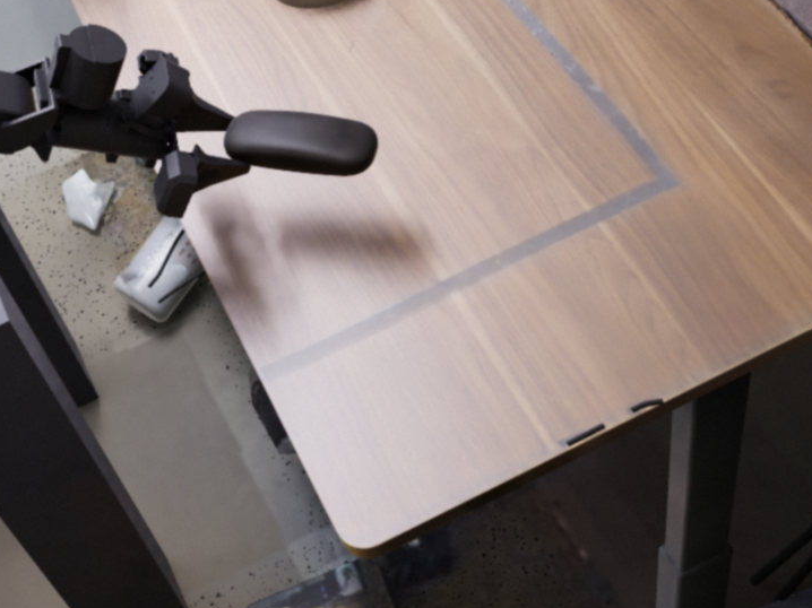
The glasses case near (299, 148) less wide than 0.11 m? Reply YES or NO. YES
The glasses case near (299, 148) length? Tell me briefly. 0.16 m or so.
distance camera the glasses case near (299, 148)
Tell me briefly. 1.44 m, roughly.
